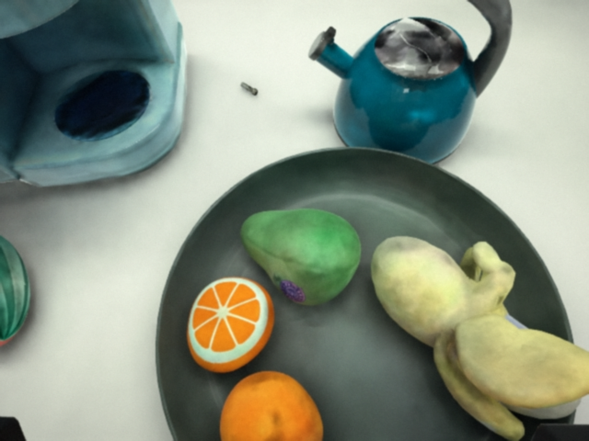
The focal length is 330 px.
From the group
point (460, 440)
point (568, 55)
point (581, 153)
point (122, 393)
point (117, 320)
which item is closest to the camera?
point (460, 440)

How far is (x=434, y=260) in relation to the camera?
0.633ft

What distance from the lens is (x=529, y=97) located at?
0.32m

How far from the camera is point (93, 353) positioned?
239mm

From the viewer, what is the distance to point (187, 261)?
0.23 meters

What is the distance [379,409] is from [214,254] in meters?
0.15

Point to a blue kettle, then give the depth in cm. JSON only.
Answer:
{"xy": [435, 114], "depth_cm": 24.7}

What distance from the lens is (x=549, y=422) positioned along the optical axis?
0.594 ft

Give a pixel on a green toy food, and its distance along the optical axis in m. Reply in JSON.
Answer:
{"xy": [298, 265], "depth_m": 0.197}

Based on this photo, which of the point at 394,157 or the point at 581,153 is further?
the point at 581,153

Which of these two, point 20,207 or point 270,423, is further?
point 20,207

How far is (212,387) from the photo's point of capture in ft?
0.71

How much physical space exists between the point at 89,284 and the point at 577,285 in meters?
0.37

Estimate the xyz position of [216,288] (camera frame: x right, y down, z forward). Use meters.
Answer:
(-0.049, 0.043, 0.209)

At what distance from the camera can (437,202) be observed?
258 mm

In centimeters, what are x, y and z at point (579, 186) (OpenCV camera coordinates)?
(23.5, -2.8, 27.3)

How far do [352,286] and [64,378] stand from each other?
0.701ft

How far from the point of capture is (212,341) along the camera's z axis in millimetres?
190

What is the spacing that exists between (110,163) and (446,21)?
38.2 cm
